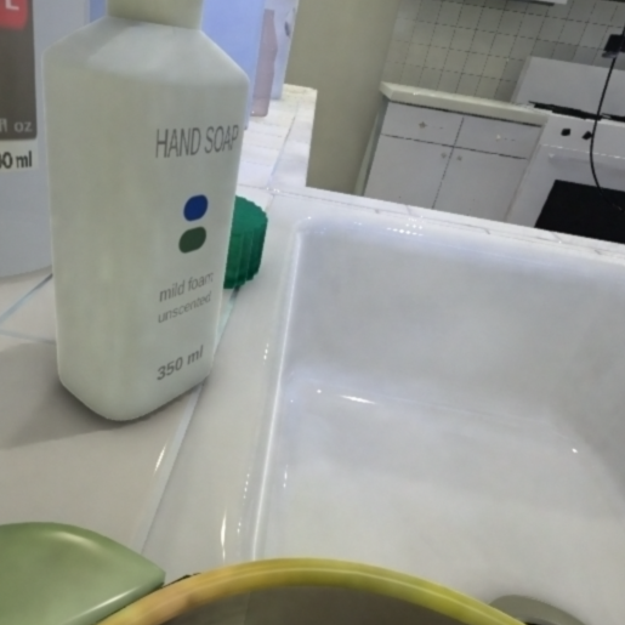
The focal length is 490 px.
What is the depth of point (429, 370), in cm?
53.4
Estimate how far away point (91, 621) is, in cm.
6.7
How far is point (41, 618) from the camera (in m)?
0.065
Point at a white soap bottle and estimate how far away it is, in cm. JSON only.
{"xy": [137, 183], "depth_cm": 14.9}
